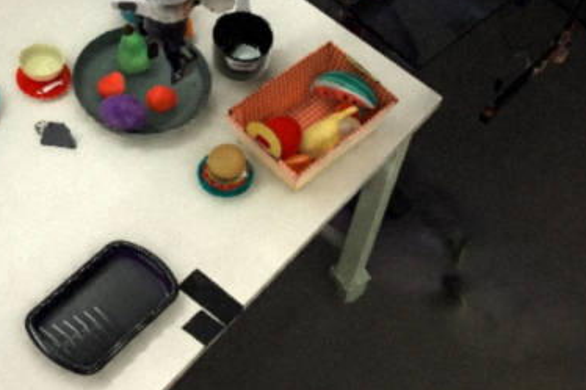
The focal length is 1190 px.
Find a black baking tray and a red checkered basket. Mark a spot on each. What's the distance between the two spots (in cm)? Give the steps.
Black baking tray: pixel (135, 282), depth ≈ 200.0 cm
Red checkered basket: pixel (249, 121), depth ≈ 215.4 cm
Difference across the image ≈ 33.3 cm
Depth difference = 215.4 − 200.0 = 15.4 cm
Straight-line distance = √(difference across the image² + depth difference²) = √(33.3² + 15.4²) = 36.7 cm
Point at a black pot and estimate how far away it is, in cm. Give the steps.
Position in the image: (231, 54)
Opposite edges: (211, 37), (273, 37)
Span in pixels = 273 − 211 = 62 px
Real span ≈ 11.9 cm
Depth = focal length × real span / span in pixels = 1190 × 11.9 / 62 = 228.4 cm
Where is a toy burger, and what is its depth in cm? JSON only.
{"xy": [231, 163], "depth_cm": 207.7}
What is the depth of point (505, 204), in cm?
315.2
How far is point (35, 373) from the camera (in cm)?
189.1
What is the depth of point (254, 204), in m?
2.122
